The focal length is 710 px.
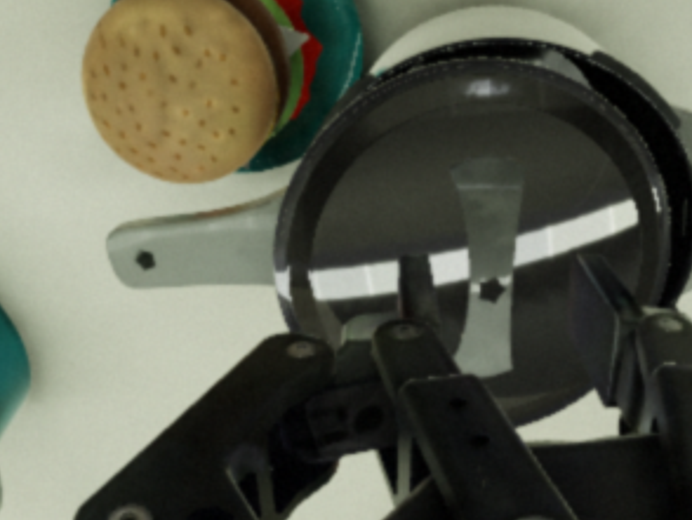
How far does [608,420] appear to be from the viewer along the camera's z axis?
32.2 cm

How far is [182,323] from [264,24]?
0.166 metres

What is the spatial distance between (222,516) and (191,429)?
0.70 inches

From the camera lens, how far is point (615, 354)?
13.5cm

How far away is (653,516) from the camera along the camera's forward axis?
81mm

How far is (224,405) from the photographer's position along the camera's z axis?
104mm

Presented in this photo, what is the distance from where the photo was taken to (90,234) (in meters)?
0.311

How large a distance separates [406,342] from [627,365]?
0.151 ft

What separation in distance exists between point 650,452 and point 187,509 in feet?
0.211

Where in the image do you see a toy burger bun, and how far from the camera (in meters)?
[198,121], 0.201 meters

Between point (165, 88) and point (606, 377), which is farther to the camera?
point (165, 88)

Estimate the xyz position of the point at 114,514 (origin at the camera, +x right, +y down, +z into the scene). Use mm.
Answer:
(-29, 32, 81)

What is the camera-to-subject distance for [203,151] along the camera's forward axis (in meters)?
0.208

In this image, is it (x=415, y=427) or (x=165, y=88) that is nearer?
(x=415, y=427)

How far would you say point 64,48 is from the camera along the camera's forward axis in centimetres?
26.9

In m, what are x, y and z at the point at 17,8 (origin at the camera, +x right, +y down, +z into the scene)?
(-0.139, -0.103, 0.263)

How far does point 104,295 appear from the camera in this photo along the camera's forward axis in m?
0.326
